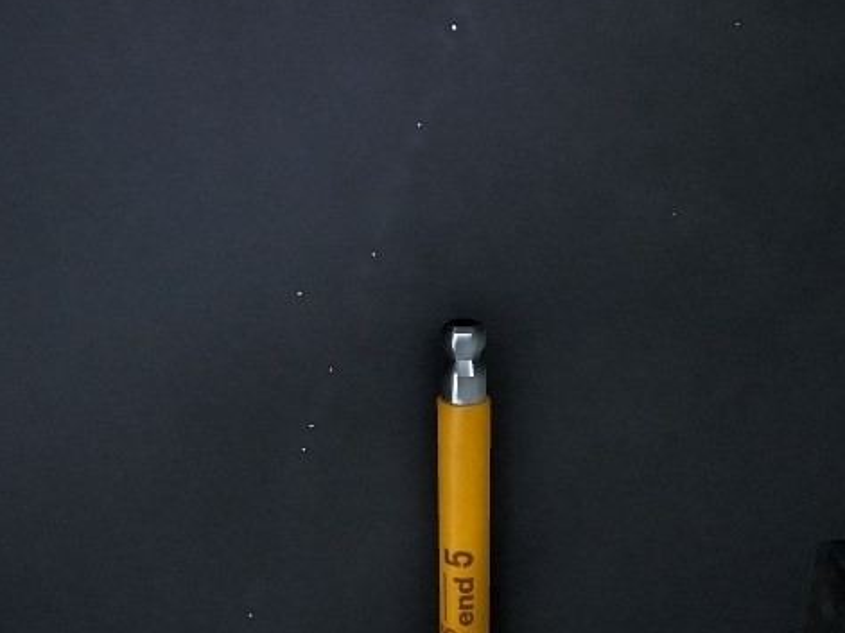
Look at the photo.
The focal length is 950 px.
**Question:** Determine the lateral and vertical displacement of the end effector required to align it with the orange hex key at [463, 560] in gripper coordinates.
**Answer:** Right 0.005 meters, down 0.025 meters.

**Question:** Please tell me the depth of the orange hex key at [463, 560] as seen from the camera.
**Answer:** Around 0.143 meters.

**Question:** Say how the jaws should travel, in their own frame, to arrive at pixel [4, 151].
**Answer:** Left 0.058 meters, up 0.034 meters, forward 0.057 meters.

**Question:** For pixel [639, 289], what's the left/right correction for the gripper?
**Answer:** Right 0.030 meters.

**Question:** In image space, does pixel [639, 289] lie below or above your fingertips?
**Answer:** Above.

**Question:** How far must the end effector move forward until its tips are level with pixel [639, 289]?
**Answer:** Around 0.057 meters.

